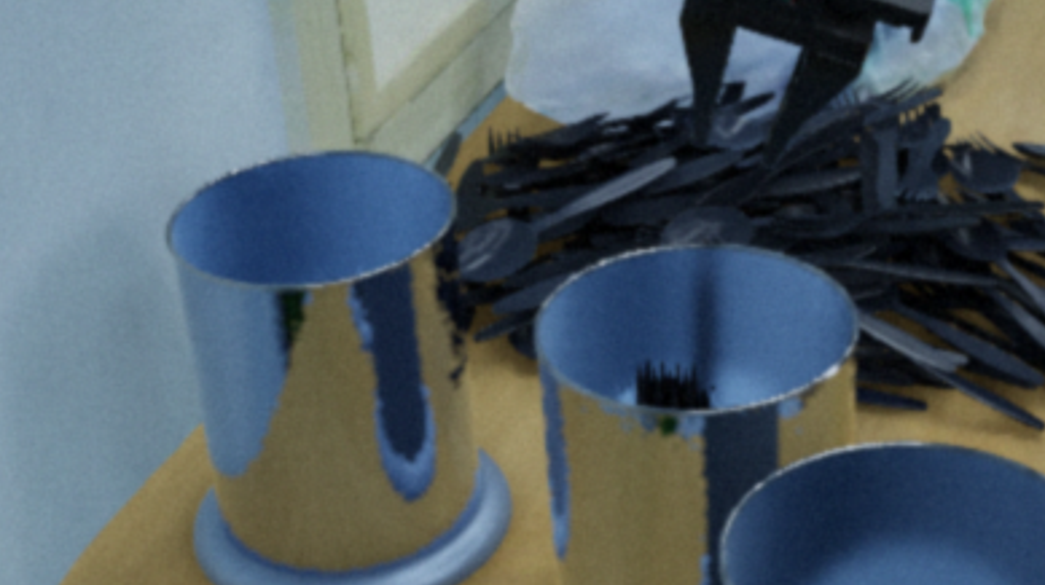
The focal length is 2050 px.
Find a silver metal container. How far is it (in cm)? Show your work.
Position in the image: (312, 524)
Opposite edges: (198, 397), (469, 373)
Size in pixels = sqrt((469 - 198)**2 + (397 - 373)**2) = 272 px
Physical size ~ 12.2 cm
Depth = focal length * physical size / size in pixels = 2050 * 12.2 / 272 = 91.9 cm
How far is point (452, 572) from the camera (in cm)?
94.1
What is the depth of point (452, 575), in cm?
94.0
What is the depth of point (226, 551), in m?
0.955
